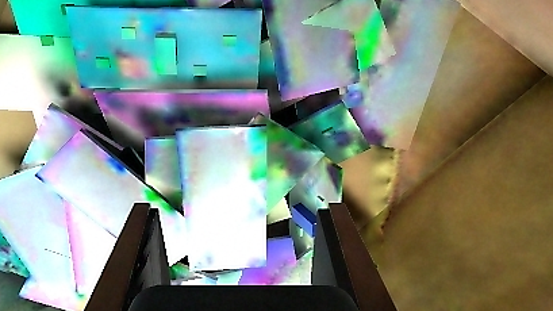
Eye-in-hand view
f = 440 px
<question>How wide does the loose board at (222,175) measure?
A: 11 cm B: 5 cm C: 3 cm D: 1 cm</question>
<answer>C</answer>
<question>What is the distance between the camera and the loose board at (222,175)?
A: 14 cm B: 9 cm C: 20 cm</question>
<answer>A</answer>
